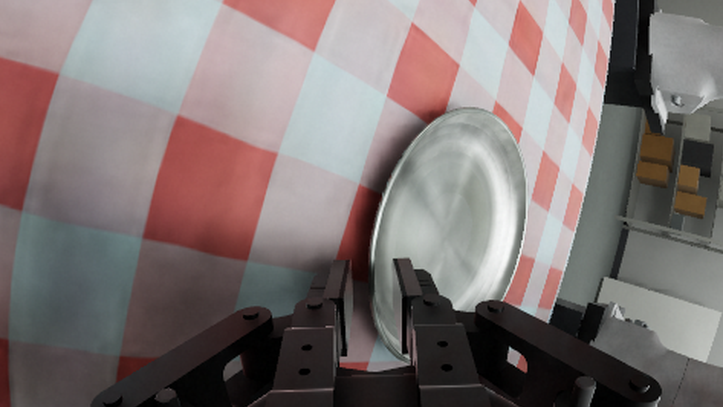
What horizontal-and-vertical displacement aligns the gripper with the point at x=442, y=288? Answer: I'd say 4.0 centimeters to the right and 2.9 centimeters down.
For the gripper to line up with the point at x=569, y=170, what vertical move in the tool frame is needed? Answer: Jog 2.3 centimeters up.
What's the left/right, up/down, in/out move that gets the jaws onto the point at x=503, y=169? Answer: 8.1 centimeters to the right, 3.5 centimeters up and 9.1 centimeters forward.
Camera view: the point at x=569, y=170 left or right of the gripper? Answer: Right, I think.
